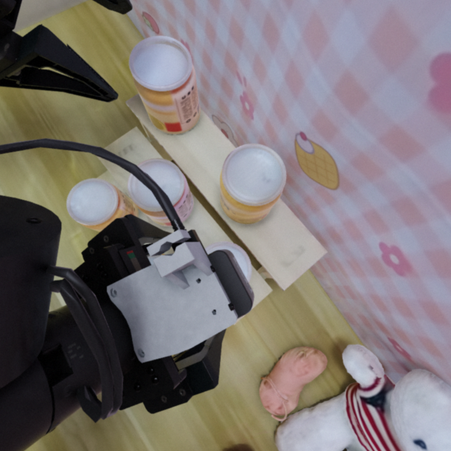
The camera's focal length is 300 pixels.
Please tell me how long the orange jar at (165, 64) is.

approximately 0.106 m

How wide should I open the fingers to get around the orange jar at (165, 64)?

approximately 0.060 m

